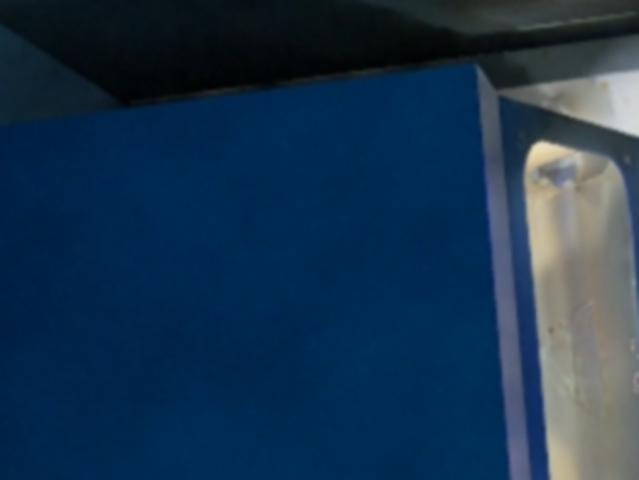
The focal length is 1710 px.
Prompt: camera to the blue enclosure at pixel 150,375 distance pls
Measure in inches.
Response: The camera is 42.2 inches from the blue enclosure at pixel 150,375.

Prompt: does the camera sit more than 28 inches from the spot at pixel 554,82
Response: Yep

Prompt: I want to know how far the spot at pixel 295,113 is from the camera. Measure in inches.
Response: Estimated at 42.4 inches.

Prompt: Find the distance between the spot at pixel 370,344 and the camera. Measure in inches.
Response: 40.8 inches or so.

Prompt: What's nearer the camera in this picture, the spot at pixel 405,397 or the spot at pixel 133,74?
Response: The spot at pixel 405,397 is the nearer one.

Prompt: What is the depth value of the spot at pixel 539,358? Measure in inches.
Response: Its depth is about 43.5 inches.

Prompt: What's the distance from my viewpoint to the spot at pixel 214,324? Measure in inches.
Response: 42.0 inches from the camera.

